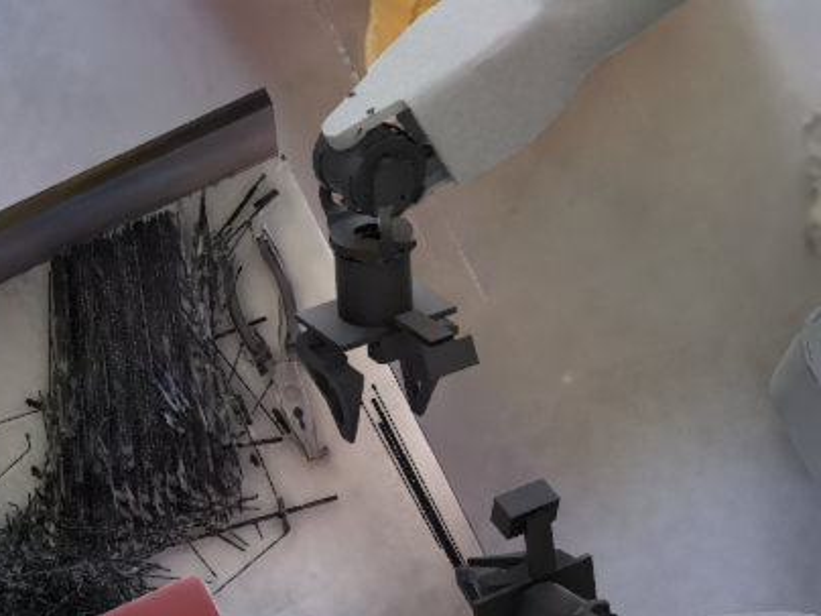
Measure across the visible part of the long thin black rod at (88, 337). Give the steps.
Actual span: about 13.6 cm
Opposite edges: (80, 260), (97, 422)
Apparent span = sqrt((97 - 80)^2 + (422 - 260)^2) = 163 px
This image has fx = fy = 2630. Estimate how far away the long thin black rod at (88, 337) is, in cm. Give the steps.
Depth = focal length * actual span / apparent span = 2630 * 13.6 / 163 = 219.4 cm
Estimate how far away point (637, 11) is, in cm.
188.6
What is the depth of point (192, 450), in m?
2.096
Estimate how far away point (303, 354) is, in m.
1.967
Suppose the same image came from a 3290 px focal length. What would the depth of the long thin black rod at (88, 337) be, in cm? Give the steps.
Depth = focal length * actual span / apparent span = 3290 * 13.6 / 163 = 274.5 cm
